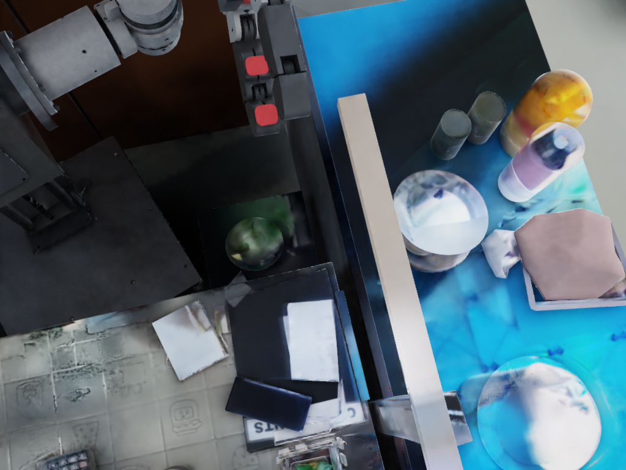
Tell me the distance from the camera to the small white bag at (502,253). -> approximately 1.50 m
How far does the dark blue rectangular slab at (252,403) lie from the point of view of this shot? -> approximately 1.25 m
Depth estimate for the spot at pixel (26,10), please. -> approximately 1.45 m
